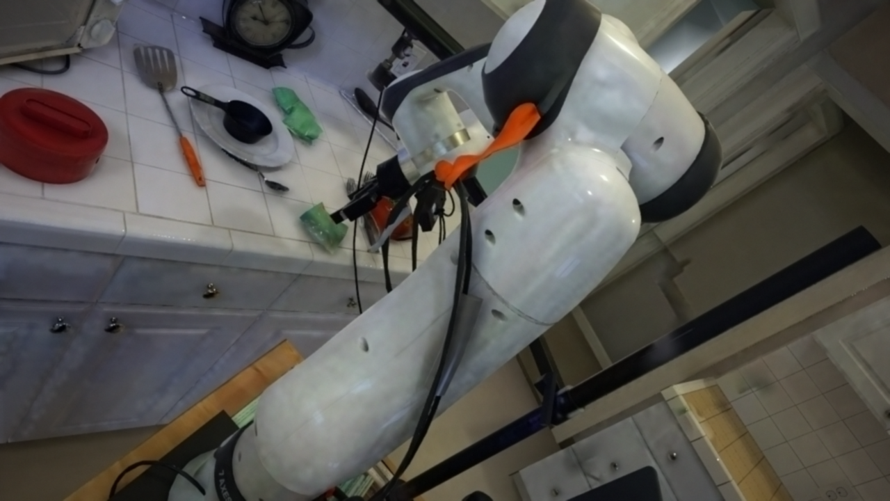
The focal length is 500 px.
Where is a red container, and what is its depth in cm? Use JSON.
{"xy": [55, 145], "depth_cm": 64.5}
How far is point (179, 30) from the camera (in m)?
1.067
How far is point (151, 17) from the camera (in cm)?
103.2
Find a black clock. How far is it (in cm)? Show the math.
Position in the image: (257, 27)
Edges: (209, 34), (314, 34)
Size in the image = 314 − 209 = 105 px
Real size ≈ 23.9 cm
Distance from the camera = focal length × real size / size in the image = 500 × 23.9 / 105 = 113.8 cm
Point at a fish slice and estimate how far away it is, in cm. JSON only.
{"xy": [167, 83], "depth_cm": 92.7}
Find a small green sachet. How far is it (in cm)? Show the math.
Position in the image: (317, 218)
Edges: (308, 210), (340, 241)
Size in the image = √((340 − 308)² + (241 − 210)²) = 45 px
Real size ≈ 8.8 cm
Distance from the camera = focal length × real size / size in the image = 500 × 8.8 / 45 = 97.8 cm
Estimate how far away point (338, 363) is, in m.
0.400
